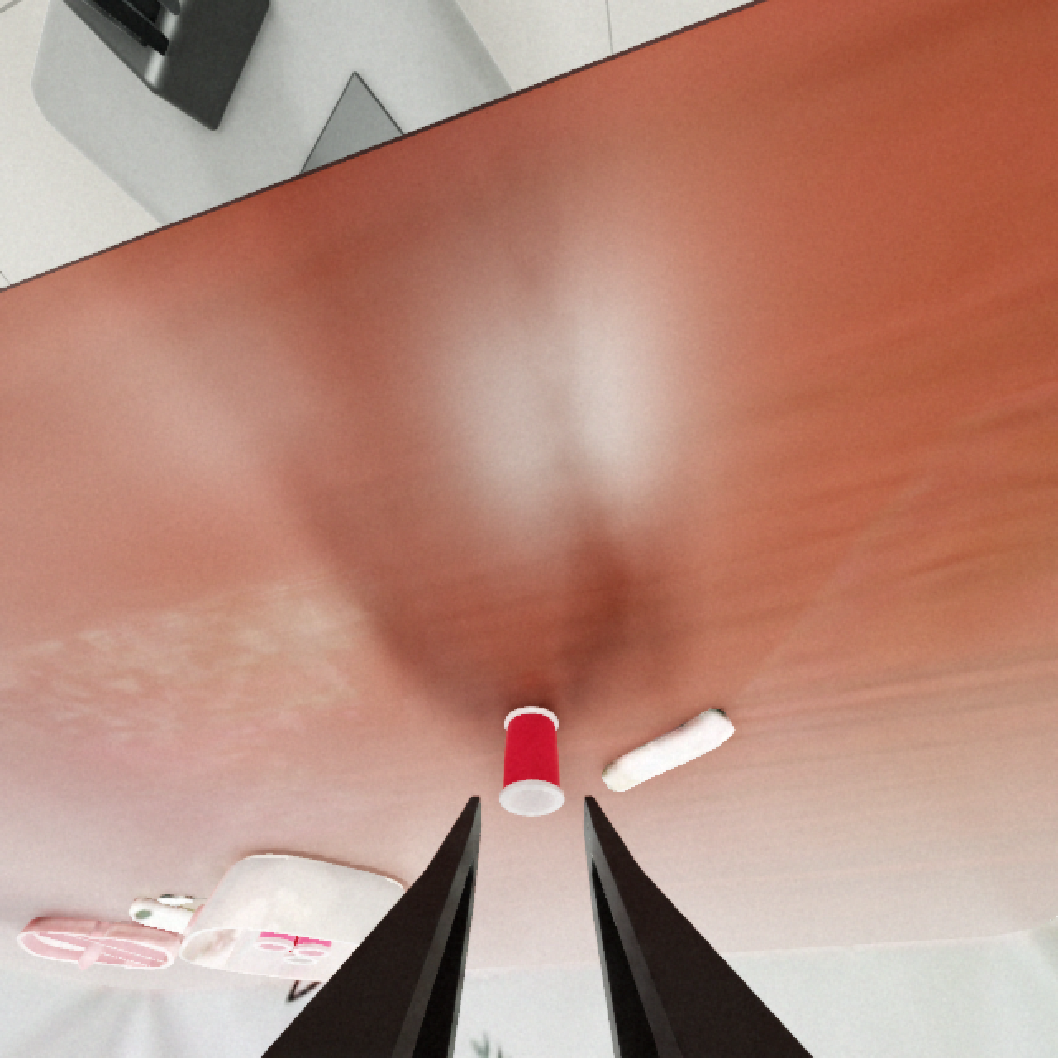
Input: Planning a pinch grasp on the red thread spool at (526,792): how wide is it?
Output: 2.0 centimeters.
Input: Compute the depth of the pink tray in camera coordinates.
Output: 31.0 centimeters.
Input: Please tell me the depth of the white rod as seen from the camera.
Output: 14.3 centimeters.
